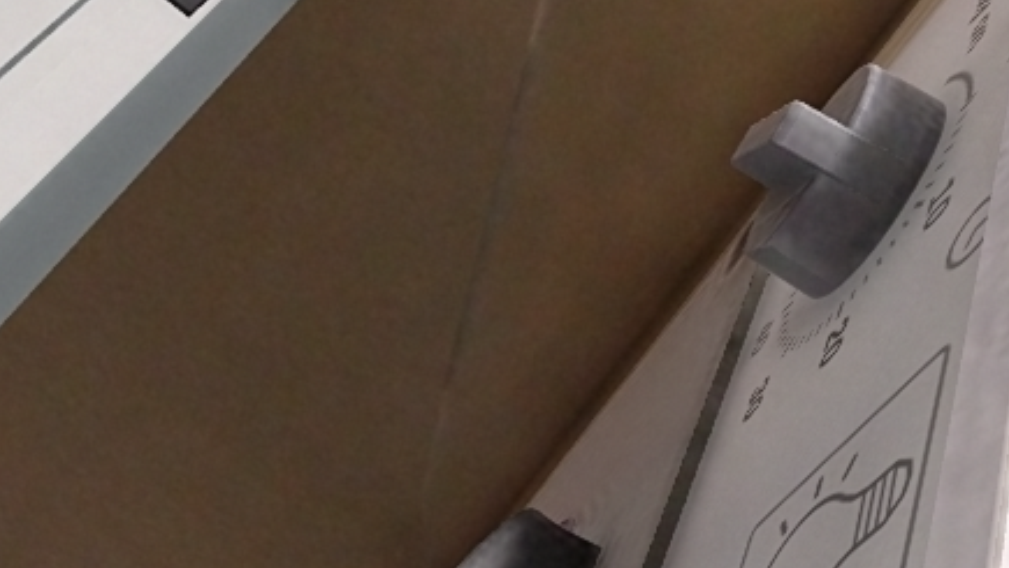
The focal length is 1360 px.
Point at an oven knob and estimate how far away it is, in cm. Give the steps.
Pixel: (819, 232)
Edge pixels: (763, 266), (888, 72)
Span in pixels = √((888 - 763)² + (266 - 72)²) = 231 px
Physical span ≈ 3.7 cm
Distance = focal length × physical span / span in pixels = 1360 × 3.7 / 231 = 21.8 cm
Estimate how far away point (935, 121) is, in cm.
21.8
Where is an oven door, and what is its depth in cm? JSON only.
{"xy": [594, 520], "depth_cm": 30.3}
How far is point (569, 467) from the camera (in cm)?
39.5
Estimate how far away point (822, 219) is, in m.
0.218
